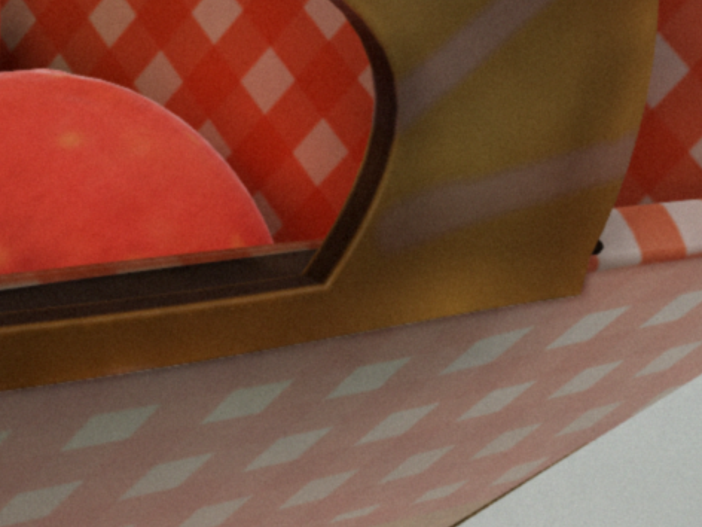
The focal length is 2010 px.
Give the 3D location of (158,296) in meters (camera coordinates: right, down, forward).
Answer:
(-0.010, 0.002, 0.111)

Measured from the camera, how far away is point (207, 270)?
0.116 metres

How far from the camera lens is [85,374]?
0.351 feet

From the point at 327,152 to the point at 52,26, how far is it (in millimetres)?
42

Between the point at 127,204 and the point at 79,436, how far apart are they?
59 millimetres

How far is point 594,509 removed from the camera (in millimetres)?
283

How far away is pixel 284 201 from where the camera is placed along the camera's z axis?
20.7 centimetres

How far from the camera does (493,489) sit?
18.9cm

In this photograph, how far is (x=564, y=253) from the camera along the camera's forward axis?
0.433 ft

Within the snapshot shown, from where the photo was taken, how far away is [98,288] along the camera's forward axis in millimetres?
111

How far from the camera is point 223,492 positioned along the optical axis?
0.149 meters

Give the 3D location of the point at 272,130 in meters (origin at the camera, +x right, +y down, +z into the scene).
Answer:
(-0.008, -0.014, 0.209)

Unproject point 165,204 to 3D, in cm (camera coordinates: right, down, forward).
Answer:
(-1.6, -0.5, 18.3)

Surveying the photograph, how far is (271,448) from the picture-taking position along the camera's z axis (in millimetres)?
144
